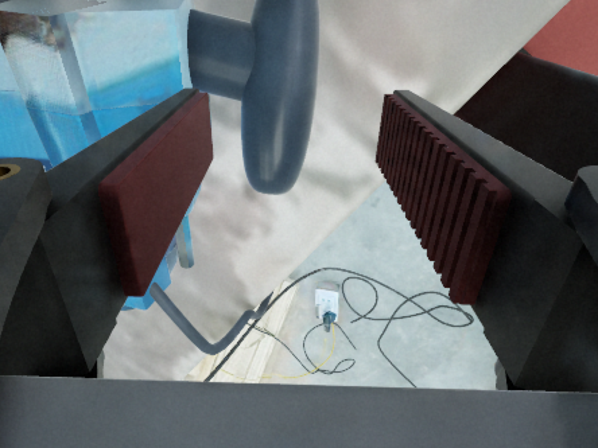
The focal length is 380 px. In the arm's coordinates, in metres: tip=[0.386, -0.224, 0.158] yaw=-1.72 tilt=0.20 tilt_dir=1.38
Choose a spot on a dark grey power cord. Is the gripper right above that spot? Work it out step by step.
Dark grey power cord: pixel (186, 326)
Going straight down, the gripper lands at: (334, 72)
Offset right in the picture ≈ -0.078 m
Offset up in the picture ≈ -0.148 m
Picture right, in the arm's axes = (cos(yaw), sin(yaw)) = (cos(-1.72), sin(-1.72)) = (-0.149, -0.989)
Picture up, in the arm's axes = (-sin(yaw), cos(yaw)) = (0.989, -0.149)
Move = offset right · picture right + offset up · picture up = -0.078 · (-0.149, -0.989) + (-0.148) · (0.989, -0.149) = (-0.135, 0.099) m
Goal = tip + move = (0.386, -0.224) + (-0.135, 0.099) = (0.251, -0.125) m
Length of the move = √((-0.135)² + 0.099²) = 0.167 m
Lined up (within 0.02 m)? 0.167 ≥ 0.02, so no
